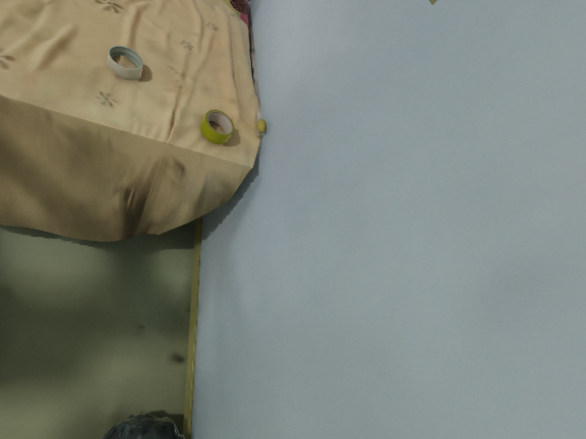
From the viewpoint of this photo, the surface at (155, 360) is 1.144 m away.
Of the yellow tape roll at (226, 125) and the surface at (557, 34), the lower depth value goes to the surface at (557, 34).
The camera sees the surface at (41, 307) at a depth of 0.999 m.
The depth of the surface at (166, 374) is 1.147 m.
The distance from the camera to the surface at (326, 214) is 0.609 m.
